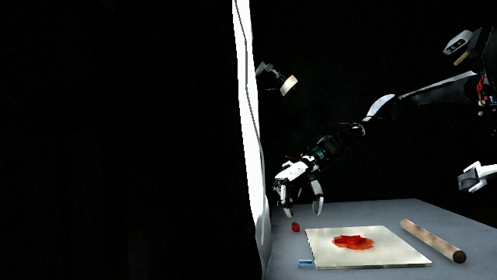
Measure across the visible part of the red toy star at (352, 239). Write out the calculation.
Real size ~ 7.4 cm
Opposite edges: (334, 241), (366, 239)
Size in pixels = sqrt((366 - 334)**2 + (241 - 239)**2) = 32 px
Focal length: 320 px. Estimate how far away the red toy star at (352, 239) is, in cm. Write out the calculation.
Distance from the camera = focal length * real size / size in pixels = 320 * 7.4 / 32 = 74.0 cm
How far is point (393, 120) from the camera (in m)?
1.129
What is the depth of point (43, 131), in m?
0.851
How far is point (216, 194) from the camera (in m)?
0.819
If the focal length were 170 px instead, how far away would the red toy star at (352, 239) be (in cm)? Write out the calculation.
Distance from the camera = focal length * real size / size in pixels = 170 * 7.4 / 32 = 39.3 cm
